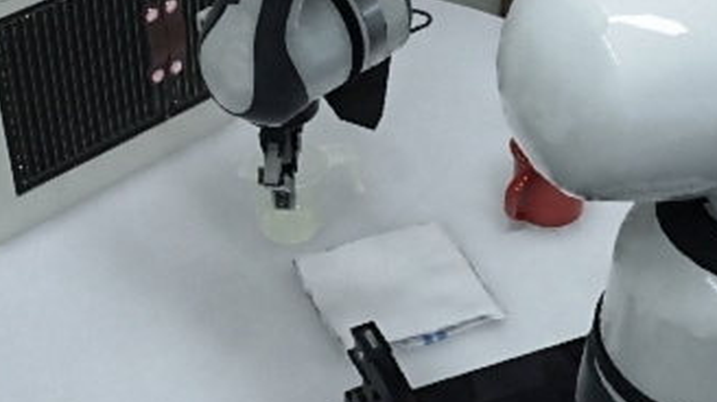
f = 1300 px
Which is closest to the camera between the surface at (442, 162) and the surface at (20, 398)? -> surface at (20, 398)
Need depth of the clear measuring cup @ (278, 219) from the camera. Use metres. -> 1.31
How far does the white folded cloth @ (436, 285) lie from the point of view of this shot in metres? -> 1.27
